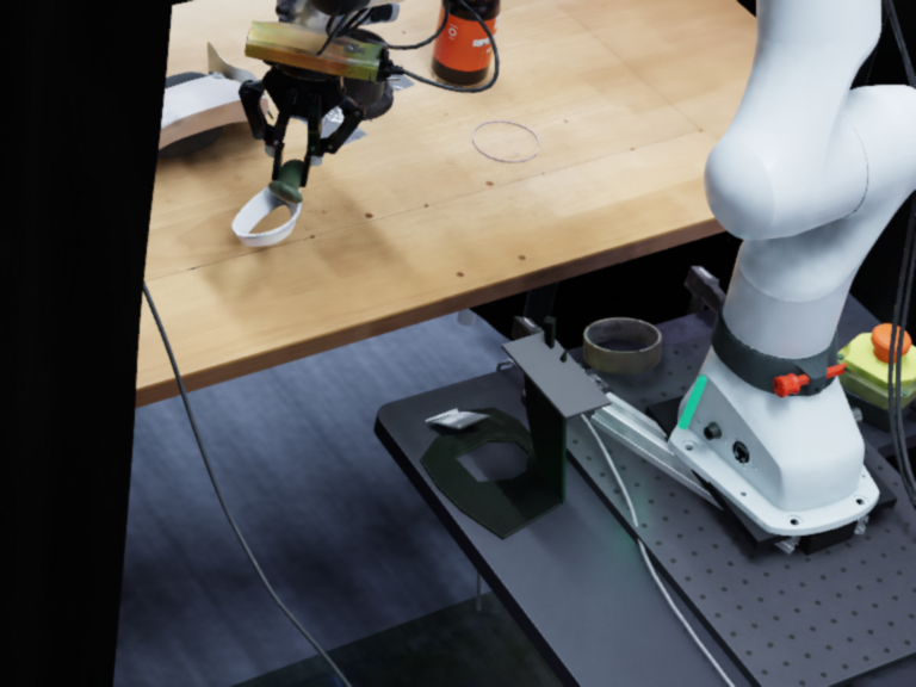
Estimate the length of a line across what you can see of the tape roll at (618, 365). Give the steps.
Actual size ≈ 8.0 cm
Opposite edges: (583, 345), (660, 345)
Size in pixels = 660 - 583 = 77 px
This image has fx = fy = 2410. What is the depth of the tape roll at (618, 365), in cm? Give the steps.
Distance = focal length · actual size / size in pixels = 2410 · 8.0 / 77 = 250.4 cm
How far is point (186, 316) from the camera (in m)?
2.471
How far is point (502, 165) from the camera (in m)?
2.751
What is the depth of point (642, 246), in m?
2.694
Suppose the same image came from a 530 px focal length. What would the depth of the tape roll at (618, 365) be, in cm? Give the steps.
Distance = focal length · actual size / size in pixels = 530 · 8.0 / 77 = 55.1 cm
